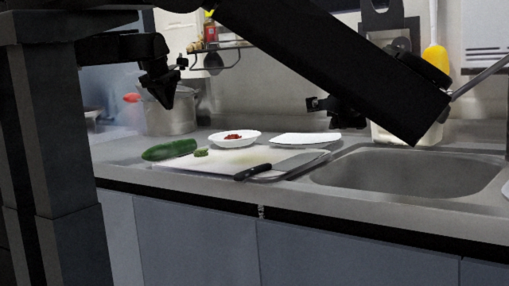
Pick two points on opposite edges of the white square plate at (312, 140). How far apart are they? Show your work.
Actual size ~ 18.9 cm
Edges: (268, 140), (338, 140)
Apparent size = 338 - 268 = 70 px
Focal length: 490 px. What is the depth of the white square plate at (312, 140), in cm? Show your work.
Distance = focal length * actual size / apparent size = 490 * 18.9 / 70 = 132.3 cm
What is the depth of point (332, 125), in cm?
107.3
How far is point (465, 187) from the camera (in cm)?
114.0
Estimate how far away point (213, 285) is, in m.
1.138
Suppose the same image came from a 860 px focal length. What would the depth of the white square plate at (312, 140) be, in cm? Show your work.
Distance = focal length * actual size / apparent size = 860 * 18.9 / 70 = 232.2 cm
